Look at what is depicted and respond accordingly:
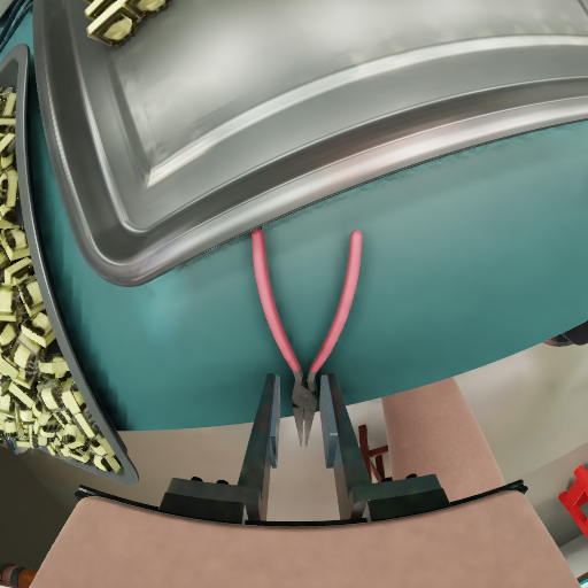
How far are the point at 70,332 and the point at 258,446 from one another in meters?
0.180

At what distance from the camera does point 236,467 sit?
122.9cm

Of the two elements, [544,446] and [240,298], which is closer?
[240,298]

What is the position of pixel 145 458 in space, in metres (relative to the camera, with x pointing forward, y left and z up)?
(1.360, 0.859, -0.952)

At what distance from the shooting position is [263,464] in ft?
0.284

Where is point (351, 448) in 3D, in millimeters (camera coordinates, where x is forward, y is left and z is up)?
(93, -20, -55)

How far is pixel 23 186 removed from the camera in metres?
0.121

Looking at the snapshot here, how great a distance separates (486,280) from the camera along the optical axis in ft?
0.401

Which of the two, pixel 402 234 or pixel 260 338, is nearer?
pixel 402 234

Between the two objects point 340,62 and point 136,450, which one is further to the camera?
point 136,450

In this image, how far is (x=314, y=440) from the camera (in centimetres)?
109.0

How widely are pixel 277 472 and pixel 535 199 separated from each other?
1.413m

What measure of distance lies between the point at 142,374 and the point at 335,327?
133 millimetres

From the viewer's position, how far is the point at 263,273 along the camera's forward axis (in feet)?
0.430

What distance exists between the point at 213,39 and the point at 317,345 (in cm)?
16.6

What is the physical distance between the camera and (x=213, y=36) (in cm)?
10.2

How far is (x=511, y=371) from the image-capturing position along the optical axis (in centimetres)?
87.0
